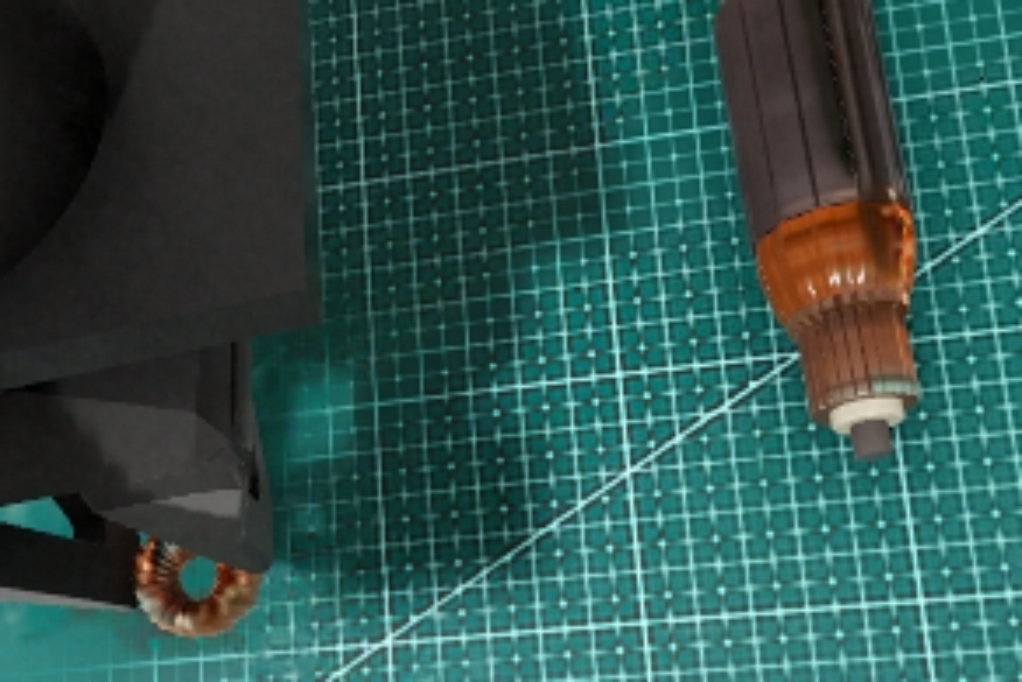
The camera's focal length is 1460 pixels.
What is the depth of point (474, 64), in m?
0.313
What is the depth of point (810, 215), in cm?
26.0
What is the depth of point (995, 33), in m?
0.288
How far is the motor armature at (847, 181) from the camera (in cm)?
25.5
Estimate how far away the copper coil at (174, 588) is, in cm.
25.1
